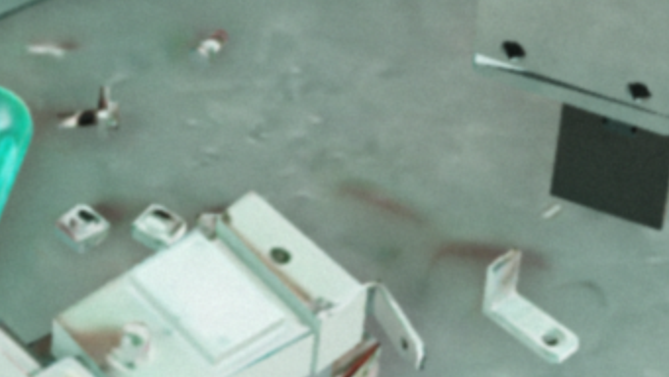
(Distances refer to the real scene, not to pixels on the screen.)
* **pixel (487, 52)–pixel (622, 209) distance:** 11.3cm
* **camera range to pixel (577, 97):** 114.2cm
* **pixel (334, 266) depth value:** 118.0cm
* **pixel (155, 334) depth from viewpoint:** 116.5cm
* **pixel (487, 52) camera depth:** 114.1cm
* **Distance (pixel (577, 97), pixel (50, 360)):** 12.5cm
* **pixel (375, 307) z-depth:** 126.4cm
